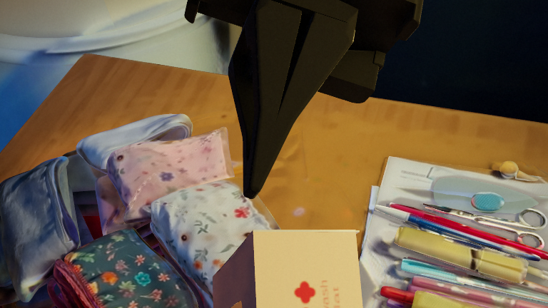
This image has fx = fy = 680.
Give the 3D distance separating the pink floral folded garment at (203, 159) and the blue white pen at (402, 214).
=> Approx. 200 millimetres
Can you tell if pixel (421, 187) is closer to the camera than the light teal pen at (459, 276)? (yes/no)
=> No
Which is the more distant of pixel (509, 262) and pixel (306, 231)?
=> Pixel (509, 262)
